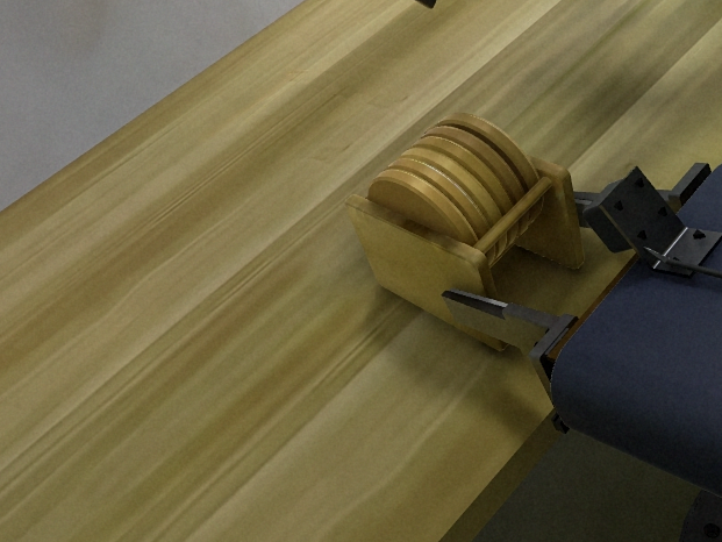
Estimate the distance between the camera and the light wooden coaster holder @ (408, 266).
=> 43.5 centimeters
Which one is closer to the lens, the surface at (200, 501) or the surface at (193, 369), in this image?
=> The surface at (200, 501)
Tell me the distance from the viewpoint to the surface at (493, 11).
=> 69.0 centimeters
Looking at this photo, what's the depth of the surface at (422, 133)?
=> 59.0 centimeters
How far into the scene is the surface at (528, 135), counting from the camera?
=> 54.9 centimeters
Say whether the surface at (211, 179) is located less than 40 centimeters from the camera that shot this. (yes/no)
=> No
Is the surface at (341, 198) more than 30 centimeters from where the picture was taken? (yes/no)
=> Yes
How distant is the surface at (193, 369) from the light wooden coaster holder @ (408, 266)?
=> 15.3 centimeters
